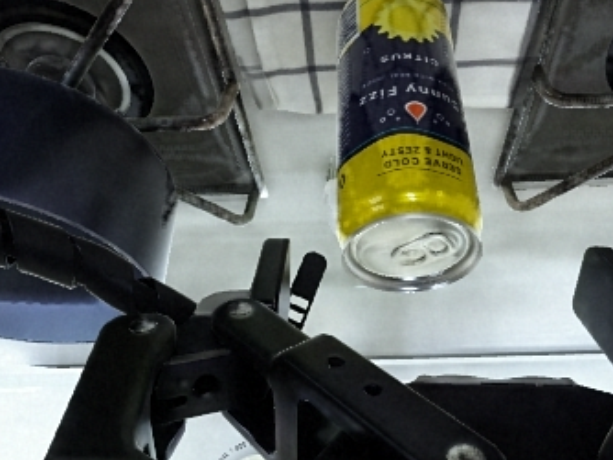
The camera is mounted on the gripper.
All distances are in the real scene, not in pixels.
How far is the spot at pixel (2, 228) from the spot at pixel (362, 46)? Roughly is fine. Say it as you would aloud.
Answer: Seventeen centimetres.
how far the spot at pixel (100, 149) from the spot at pixel (259, 83)
Roughly is fine. Say it as you would aloud.
Answer: Ten centimetres.
How far is the spot at pixel (500, 105) to the spot at pixel (419, 239)? Roughly is fine. Say it as you would aloud.
Answer: Seventeen centimetres.
How far away does the spot at pixel (259, 83) sit from the point where this was shot? Roughly is fine. Say it as you would aloud.
Answer: Thirty-three centimetres.
Of the spot at pixel (100, 149) and the spot at pixel (419, 239), which lies nearer to the camera?
Answer: The spot at pixel (419, 239).
